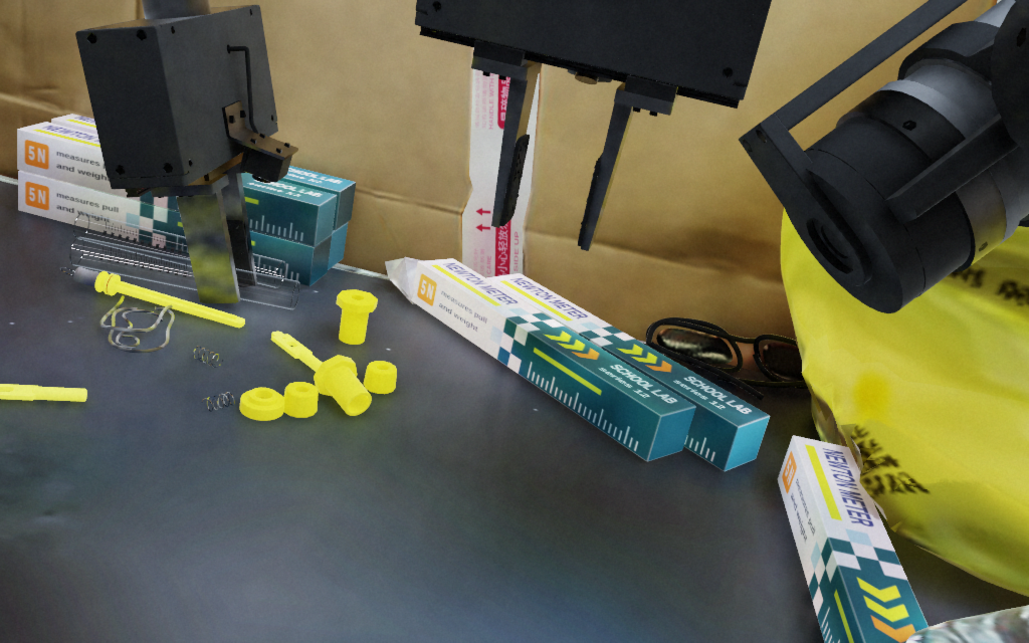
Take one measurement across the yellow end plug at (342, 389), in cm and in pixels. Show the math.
True size ≈ 3.4 cm
Edges: (328, 359), (355, 415)
Size in pixels = sqrt((355 - 328)^2 + (415 - 359)^2) = 62 px
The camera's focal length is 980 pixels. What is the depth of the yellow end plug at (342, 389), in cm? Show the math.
Distance from the camera = focal length * true size / size in pixels = 980 * 3.4 / 62 = 53.7 cm
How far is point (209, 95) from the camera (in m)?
0.558
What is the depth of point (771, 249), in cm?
68.5
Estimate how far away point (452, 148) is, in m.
0.697
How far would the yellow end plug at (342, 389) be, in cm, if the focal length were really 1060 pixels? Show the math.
Distance from the camera = focal length * true size / size in pixels = 1060 * 3.4 / 62 = 58.1 cm
